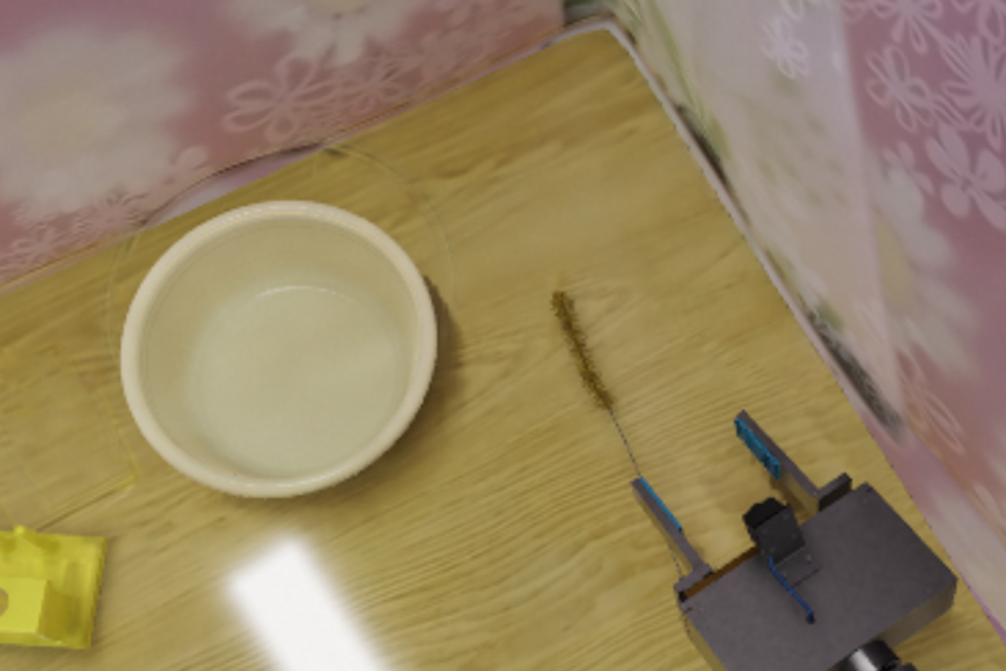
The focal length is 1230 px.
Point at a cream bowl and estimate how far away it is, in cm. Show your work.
Position in the image: (303, 345)
Edges: (121, 349), (436, 349)
Size in the image = 436 − 121 = 315 px
True size ≈ 22.8 cm
Depth = focal length × true size / size in the image = 1230 × 22.8 / 315 = 89.0 cm
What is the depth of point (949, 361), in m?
0.780
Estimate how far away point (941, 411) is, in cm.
84.9
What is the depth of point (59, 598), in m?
0.875
